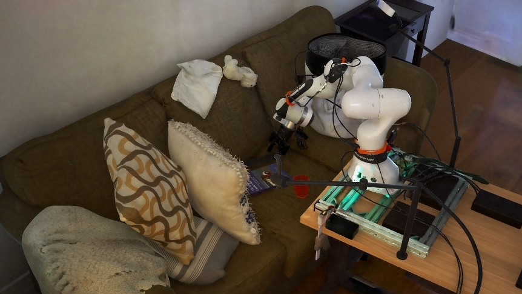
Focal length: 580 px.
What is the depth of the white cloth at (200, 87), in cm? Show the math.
Actual size: about 18.9 cm
Opposite edges: (176, 79), (216, 93)
Size in the image = sqrt((216 - 176)^2 + (93 - 79)^2) = 42 px
Distance from the camera = focal length * actual size / size in the image = 580 * 18.9 / 42 = 261.0 cm
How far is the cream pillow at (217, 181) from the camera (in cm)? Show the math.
Actual size: about 51.6 cm
Opposite edges: (194, 126), (244, 243)
Size in the image = sqrt((244 - 194)^2 + (243 - 126)^2) = 127 px
Distance from the camera = focal length * actual size / size in the image = 580 * 51.6 / 127 = 235.7 cm
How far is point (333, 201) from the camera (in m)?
2.249
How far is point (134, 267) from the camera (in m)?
1.945
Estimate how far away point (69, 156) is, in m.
2.220
